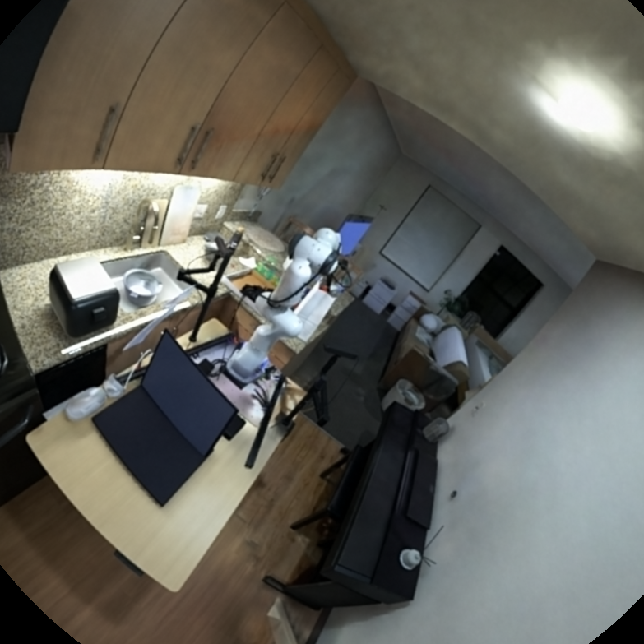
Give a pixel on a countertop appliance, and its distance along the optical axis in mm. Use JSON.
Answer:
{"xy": [82, 302], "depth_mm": 805}

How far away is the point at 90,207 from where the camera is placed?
104.5 centimetres

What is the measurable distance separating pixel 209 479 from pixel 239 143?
153.0cm

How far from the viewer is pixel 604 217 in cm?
81.2

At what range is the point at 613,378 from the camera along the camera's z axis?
744mm

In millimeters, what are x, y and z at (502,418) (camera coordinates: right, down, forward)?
(1015, 562, 1373)

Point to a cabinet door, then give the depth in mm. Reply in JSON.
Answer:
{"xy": [242, 13], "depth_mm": 618}

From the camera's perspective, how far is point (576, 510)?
55.6cm

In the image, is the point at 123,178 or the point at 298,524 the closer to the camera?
the point at 123,178

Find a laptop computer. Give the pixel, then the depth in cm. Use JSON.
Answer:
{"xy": [165, 433], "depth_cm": 93.3}

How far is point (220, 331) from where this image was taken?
1.557 meters

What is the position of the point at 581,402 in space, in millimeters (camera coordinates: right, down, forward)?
(1104, 369, 865)

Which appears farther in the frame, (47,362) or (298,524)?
(298,524)

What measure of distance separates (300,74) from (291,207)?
74.40 inches

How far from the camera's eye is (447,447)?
1702 millimetres

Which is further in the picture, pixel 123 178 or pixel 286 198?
pixel 286 198

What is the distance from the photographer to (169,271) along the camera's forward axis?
1.699m

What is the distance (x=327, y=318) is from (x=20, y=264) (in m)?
1.947

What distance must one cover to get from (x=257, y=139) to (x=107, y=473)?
65.28 inches

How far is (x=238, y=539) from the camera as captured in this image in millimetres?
1370
